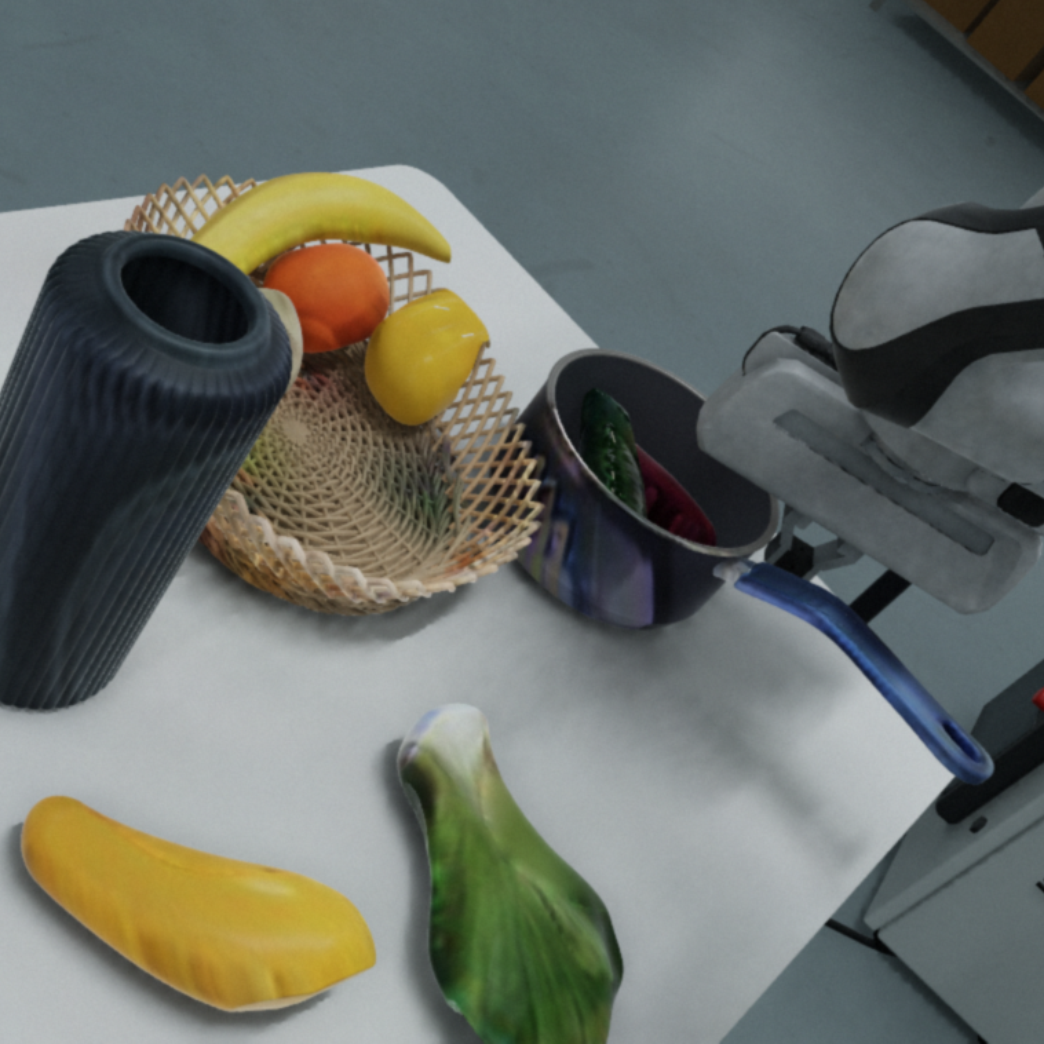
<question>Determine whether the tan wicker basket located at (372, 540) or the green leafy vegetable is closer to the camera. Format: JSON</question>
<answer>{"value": "green leafy vegetable"}</answer>
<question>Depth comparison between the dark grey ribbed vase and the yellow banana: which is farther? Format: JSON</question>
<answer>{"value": "yellow banana"}</answer>
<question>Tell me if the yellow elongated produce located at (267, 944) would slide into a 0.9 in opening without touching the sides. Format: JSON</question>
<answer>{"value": false}</answer>
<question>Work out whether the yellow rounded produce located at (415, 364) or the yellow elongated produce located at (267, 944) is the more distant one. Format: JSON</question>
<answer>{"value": "yellow rounded produce"}</answer>
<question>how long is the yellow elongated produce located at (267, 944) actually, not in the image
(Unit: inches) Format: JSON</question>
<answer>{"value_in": 5.4}</answer>
